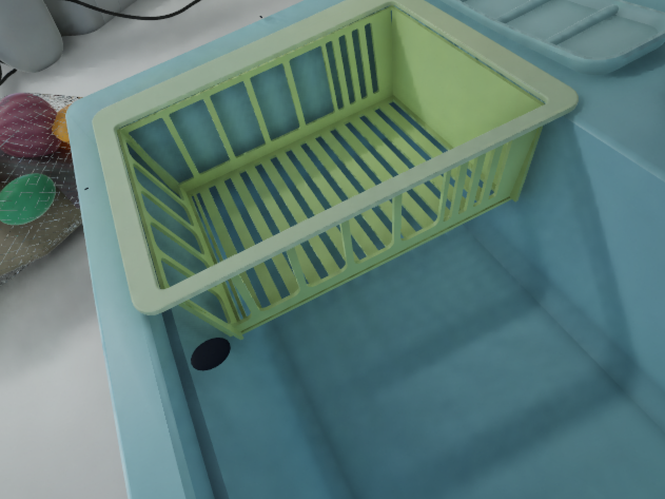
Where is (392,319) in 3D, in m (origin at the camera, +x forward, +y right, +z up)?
(0.254, 0.029, -0.035)

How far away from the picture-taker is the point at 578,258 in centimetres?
22.0

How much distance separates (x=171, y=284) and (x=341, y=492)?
11.3cm

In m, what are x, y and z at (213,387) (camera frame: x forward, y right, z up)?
(0.172, -0.045, -0.050)

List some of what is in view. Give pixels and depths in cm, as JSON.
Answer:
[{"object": "toy dish rack", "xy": [472, 125], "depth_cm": 23.1}]

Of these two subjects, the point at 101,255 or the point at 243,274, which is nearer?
the point at 101,255

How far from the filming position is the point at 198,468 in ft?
0.46

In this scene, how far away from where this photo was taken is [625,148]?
6.75 inches

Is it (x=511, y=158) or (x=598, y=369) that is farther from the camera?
(x=598, y=369)

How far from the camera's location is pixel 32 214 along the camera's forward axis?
0.27m

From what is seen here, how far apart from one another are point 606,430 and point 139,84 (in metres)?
0.27

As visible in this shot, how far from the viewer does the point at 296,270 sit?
0.19 meters

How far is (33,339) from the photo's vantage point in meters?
0.28

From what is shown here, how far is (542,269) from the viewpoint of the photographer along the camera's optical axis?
24.8cm

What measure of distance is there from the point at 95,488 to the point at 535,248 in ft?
0.82

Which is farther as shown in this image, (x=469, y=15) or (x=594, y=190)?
(x=469, y=15)

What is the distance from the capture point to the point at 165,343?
0.541 feet

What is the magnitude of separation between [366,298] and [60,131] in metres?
0.22
